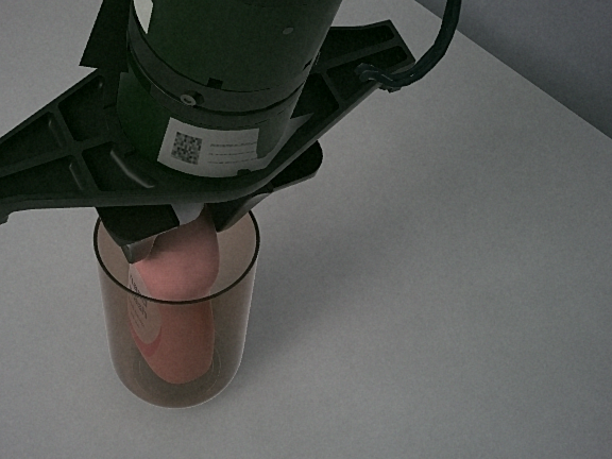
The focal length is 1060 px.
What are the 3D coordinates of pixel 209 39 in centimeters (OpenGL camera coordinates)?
(-2.5, 5.0, -27.7)

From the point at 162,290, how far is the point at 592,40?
43.0 cm

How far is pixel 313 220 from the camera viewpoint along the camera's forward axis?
0.58m

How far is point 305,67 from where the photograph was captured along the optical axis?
0.31 meters

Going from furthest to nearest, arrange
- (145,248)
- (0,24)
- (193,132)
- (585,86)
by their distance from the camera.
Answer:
(585,86), (0,24), (145,248), (193,132)

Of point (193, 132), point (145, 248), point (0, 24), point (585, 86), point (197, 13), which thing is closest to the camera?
point (197, 13)

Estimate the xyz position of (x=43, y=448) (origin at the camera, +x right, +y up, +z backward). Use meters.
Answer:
(-0.120, -0.100, -0.482)

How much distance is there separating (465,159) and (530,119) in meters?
0.06

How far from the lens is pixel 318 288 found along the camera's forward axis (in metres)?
0.56

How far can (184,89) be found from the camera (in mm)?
300

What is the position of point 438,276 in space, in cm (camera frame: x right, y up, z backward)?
(7.0, -2.5, -56.8)

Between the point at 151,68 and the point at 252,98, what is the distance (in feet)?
0.10

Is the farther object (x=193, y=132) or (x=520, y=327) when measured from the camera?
(x=520, y=327)

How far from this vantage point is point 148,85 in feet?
1.03

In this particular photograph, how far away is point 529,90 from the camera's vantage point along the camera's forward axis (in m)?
0.67

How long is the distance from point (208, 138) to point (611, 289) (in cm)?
32.5

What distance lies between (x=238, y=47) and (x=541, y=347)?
32.0 cm

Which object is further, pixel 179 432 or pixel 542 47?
pixel 542 47

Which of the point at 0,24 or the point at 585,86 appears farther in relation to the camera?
the point at 585,86

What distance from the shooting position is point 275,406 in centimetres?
50.8

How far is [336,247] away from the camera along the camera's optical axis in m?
0.57

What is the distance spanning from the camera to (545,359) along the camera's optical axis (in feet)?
1.77

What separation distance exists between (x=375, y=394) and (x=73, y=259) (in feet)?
0.56
